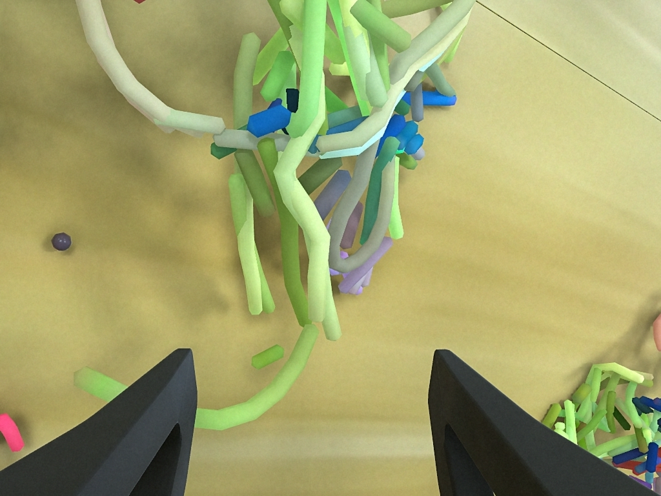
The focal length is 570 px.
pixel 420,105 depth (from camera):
20 centimeters
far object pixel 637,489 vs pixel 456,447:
Pixel 456,447
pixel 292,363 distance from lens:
16 centimeters
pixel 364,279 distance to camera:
22 centimeters
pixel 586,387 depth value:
35 centimeters
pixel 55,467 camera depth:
7 centimeters
